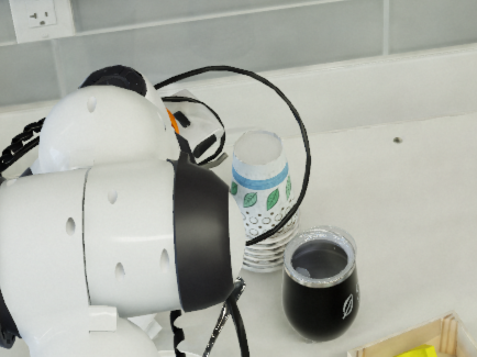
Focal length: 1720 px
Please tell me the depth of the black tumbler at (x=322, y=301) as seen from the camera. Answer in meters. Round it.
About 1.9 meters.

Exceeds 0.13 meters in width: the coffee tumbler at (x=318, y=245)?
No.

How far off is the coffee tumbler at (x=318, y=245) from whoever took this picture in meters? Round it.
About 1.9 meters.

